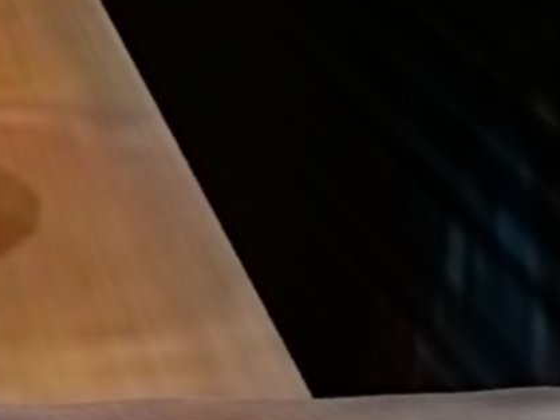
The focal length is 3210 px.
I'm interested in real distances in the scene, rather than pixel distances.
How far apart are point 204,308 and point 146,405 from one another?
3.09 inches

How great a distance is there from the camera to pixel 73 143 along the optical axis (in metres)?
0.711

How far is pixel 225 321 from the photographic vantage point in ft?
1.936

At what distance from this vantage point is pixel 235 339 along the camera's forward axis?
0.580 m

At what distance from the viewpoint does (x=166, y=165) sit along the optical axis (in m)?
0.696

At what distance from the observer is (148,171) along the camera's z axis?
0.690 metres

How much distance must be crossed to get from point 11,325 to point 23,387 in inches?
1.35

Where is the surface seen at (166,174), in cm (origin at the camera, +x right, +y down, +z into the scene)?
(-2.4, -0.8, 68.8)

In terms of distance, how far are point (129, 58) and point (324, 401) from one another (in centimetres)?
27.9

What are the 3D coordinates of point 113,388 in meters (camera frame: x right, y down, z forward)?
(-0.029, 0.031, 0.552)

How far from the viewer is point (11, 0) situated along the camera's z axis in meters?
0.852

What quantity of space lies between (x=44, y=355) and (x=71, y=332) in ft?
0.046

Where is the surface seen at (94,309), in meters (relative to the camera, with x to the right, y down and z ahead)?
(-0.034, 0.018, 0.595)

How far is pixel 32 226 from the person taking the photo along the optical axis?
2.121ft

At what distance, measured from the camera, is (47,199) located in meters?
0.666

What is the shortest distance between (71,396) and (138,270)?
0.075 metres

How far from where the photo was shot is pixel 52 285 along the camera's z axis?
1.996ft
